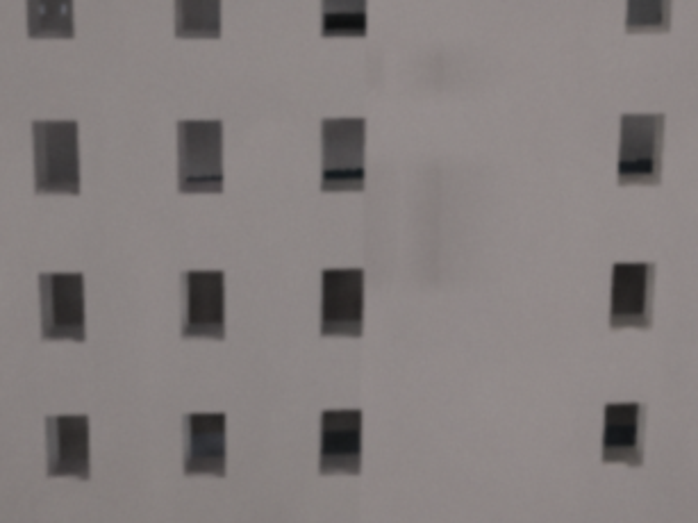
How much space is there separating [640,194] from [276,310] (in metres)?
0.014

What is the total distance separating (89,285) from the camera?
0.052 m

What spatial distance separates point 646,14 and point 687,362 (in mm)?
330

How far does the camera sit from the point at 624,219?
51 mm

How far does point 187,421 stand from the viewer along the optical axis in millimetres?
54

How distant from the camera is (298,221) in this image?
0.051 m

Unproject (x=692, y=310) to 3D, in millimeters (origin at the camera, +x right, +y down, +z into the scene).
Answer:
(13, 2, 51)

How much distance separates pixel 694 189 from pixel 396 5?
0.49 inches

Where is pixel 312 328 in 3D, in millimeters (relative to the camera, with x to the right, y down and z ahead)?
(-1, 2, 52)

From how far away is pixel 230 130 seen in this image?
0.166 feet

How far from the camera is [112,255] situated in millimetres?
52

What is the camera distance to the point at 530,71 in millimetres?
50

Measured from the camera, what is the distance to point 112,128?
51 millimetres

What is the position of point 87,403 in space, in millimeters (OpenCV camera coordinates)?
(-10, 5, 53)

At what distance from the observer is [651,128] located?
0.379 meters

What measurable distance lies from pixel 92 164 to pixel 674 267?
0.84 inches
